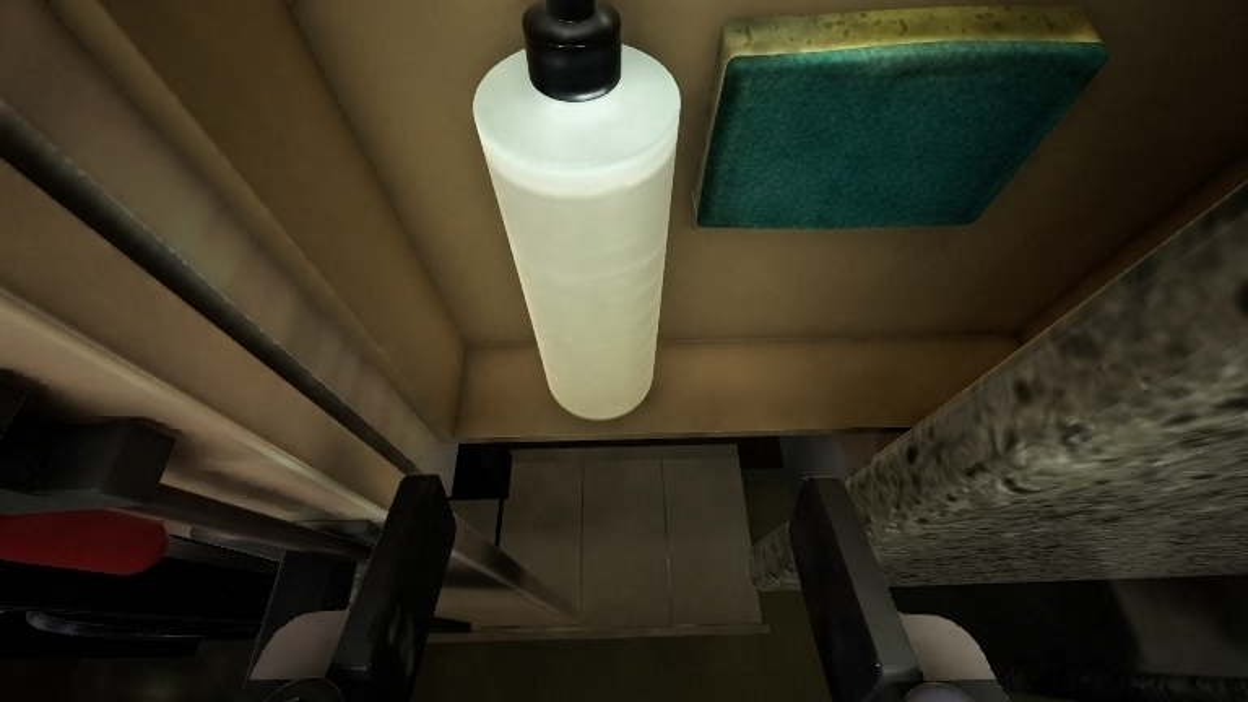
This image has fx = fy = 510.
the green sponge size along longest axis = 12.3 centimeters
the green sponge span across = 8.4 centimeters
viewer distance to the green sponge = 17.8 centimeters
